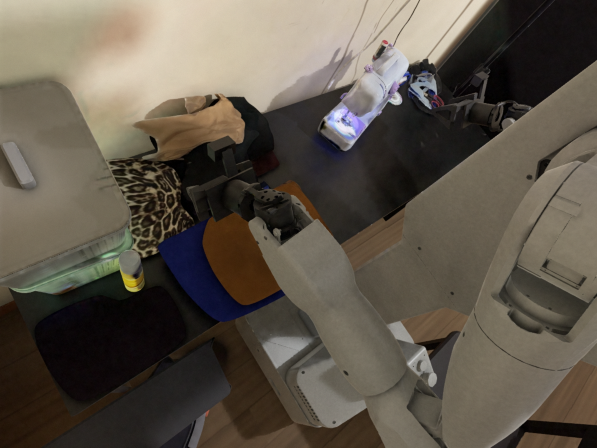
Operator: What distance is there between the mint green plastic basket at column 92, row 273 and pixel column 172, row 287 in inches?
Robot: 6.4 inches.
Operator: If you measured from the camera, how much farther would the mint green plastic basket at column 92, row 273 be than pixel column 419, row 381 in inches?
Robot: 4.2 inches.
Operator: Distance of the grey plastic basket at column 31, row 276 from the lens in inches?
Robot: 21.5 inches.
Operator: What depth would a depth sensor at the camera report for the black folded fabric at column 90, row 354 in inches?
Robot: 25.5 inches.
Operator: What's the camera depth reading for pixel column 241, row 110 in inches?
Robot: 36.5 inches.
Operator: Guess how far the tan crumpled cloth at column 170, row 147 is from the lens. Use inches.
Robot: 31.6 inches.
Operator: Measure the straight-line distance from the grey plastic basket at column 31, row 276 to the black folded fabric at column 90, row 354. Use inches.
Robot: 7.5 inches.
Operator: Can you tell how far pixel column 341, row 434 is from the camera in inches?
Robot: 58.8 inches.
